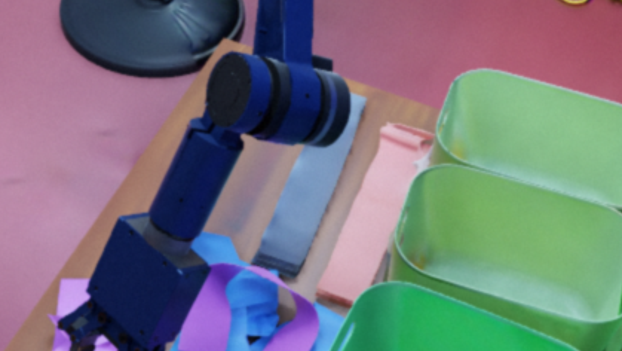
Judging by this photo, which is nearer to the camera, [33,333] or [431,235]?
[33,333]

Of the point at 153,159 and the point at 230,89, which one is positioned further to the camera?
the point at 153,159

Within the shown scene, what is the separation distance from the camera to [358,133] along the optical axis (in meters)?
1.539

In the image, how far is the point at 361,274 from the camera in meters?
1.365

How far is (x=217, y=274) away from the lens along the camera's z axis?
1286 millimetres

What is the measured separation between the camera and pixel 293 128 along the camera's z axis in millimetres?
967

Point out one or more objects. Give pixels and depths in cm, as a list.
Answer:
- black pedestal fan (110, 20): 270.7 cm
- blue band (241, 286): 131.6 cm
- light green bin (535, 118): 146.0 cm

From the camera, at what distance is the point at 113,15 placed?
271.7 cm

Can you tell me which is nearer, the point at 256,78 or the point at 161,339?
the point at 256,78

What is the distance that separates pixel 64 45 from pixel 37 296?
2.351 ft

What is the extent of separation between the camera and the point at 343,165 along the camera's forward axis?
1495 mm

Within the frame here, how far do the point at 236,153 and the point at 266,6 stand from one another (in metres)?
0.126

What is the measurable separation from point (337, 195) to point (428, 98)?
1284mm

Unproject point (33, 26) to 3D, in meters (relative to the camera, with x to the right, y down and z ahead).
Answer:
(-0.627, -0.339, 2.733)

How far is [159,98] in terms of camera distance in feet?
8.569

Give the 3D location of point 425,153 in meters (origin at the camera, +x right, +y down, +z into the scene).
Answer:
(0.139, -0.026, 1.520)

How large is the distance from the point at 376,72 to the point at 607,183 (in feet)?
4.297

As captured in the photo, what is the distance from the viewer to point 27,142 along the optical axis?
8.121 feet
